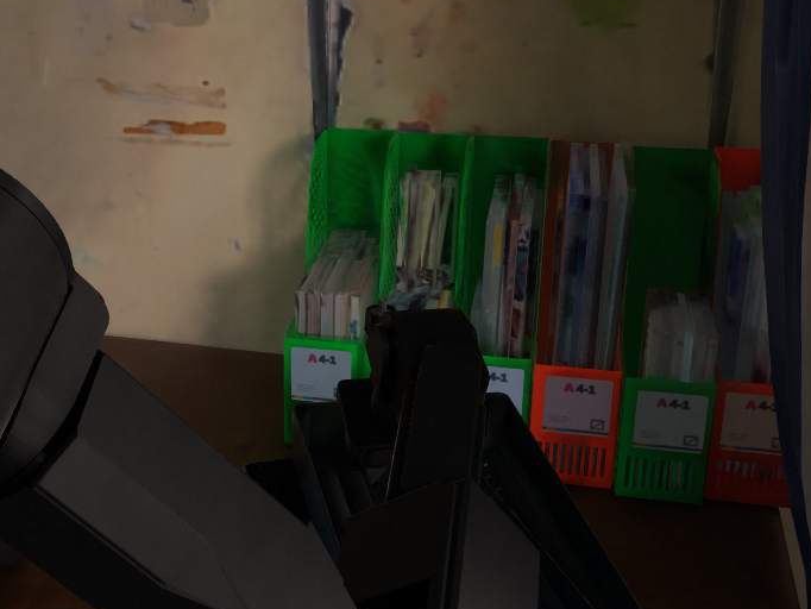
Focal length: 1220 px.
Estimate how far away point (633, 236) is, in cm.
153.8
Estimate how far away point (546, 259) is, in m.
1.590
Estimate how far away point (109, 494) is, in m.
0.543
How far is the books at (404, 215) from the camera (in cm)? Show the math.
Physical size ≈ 16.5 cm
Edge pixels: (399, 290), (409, 164)
Size in pixels = √((409 - 399)² + (290 - 164)²) = 126 px
Depth = focal length · physical size / size in pixels = 1220 · 16.5 / 126 = 159.8 cm
